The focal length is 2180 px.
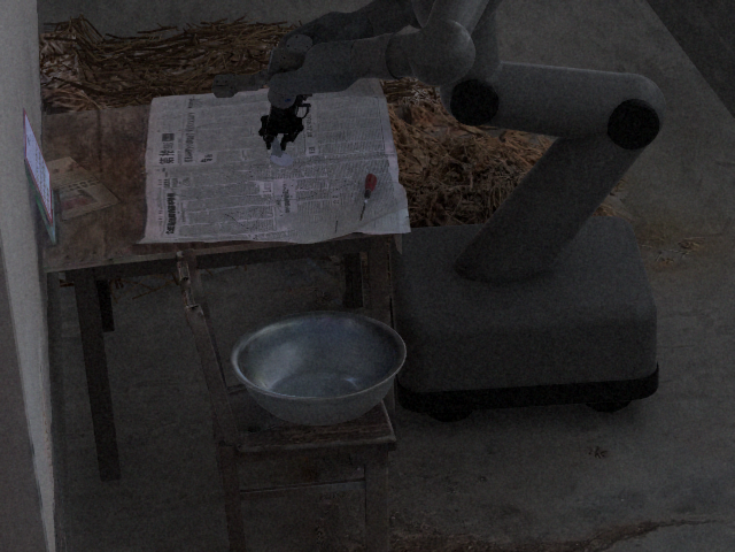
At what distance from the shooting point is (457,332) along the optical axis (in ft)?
15.38

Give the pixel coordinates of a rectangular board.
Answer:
(32, 167)

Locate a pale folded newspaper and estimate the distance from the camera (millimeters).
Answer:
(82, 183), 4723 millimeters

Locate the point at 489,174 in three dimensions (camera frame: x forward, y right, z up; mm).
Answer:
(5563, 312, 259)

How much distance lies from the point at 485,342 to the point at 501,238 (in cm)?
24.7

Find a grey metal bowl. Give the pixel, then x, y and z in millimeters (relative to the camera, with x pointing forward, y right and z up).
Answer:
(369, 354), at (4535, 4, -163)

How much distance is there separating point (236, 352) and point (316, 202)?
1.234 ft

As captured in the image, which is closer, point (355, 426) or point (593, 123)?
point (355, 426)

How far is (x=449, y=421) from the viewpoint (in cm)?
481.9

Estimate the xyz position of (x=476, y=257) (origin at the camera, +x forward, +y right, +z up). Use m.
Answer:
(4.833, 0.240, 0.042)

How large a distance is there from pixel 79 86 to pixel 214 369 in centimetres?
179.7

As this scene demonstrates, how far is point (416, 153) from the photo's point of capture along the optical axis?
588.7 cm

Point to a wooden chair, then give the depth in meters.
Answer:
(233, 422), 4.276 meters

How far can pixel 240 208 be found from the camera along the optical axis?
4570 millimetres

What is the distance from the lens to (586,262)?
192.00 inches

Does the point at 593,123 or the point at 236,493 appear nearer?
the point at 236,493

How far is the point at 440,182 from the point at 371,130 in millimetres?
770

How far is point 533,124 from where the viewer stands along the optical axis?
4.66 m

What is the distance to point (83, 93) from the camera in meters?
5.80

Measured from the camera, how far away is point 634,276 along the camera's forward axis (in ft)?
15.78
